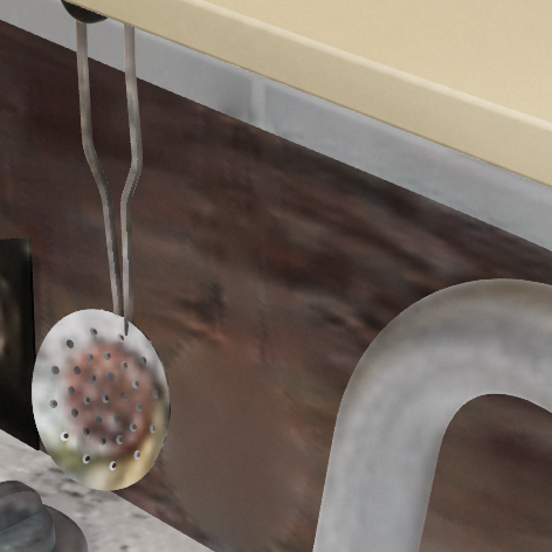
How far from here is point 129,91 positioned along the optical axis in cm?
57.5

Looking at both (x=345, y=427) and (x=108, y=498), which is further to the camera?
(x=108, y=498)

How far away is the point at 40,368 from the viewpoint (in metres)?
0.628

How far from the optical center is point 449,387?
0.403m

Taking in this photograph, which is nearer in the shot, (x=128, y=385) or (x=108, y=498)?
(x=128, y=385)

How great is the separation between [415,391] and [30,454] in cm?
35.4

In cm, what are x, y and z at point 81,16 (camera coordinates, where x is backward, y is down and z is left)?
(-56.7, -5.9, 4.4)

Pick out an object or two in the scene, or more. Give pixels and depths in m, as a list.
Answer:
- round metal strainer ladle [80,354]: 0.621 m

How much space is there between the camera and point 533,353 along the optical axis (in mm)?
383

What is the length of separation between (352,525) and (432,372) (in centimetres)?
4.1

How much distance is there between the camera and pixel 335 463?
42.8 cm

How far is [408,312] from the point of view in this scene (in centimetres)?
40.8

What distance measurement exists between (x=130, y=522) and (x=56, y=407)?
94 millimetres

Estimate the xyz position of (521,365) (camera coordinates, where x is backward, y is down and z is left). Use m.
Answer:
(-0.385, 0.014, -0.038)

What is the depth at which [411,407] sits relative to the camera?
411 millimetres

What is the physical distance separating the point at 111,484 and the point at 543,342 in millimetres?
251

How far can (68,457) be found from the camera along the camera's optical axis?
0.625 metres

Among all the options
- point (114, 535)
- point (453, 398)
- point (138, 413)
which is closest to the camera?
point (453, 398)
